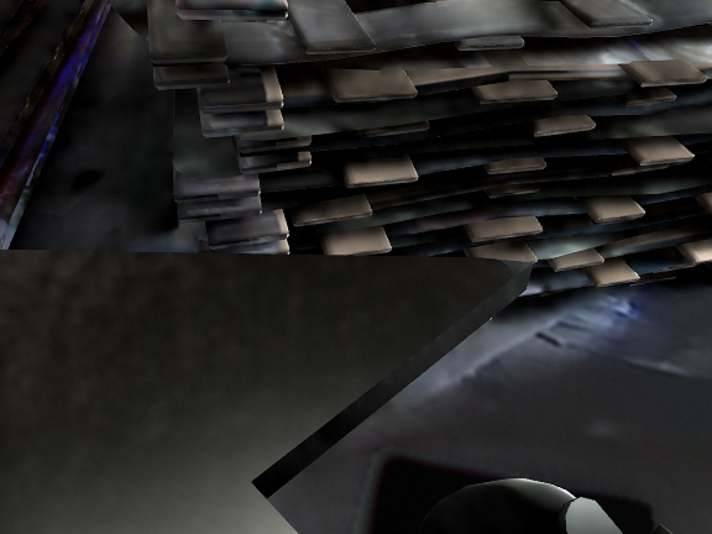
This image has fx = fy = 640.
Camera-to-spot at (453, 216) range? About 29.3 cm from the camera.
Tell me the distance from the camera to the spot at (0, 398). Roughly 13.8 cm.
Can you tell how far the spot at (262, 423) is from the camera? Roughly 13.4 cm from the viewpoint.
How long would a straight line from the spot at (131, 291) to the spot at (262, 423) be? approx 5.5 cm
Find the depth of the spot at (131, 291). Somewhere near 16.4 cm.
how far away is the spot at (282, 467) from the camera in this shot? Around 13.0 cm.
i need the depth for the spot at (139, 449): 12.9 cm, roughly.
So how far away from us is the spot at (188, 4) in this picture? Its depth is about 18.3 cm.
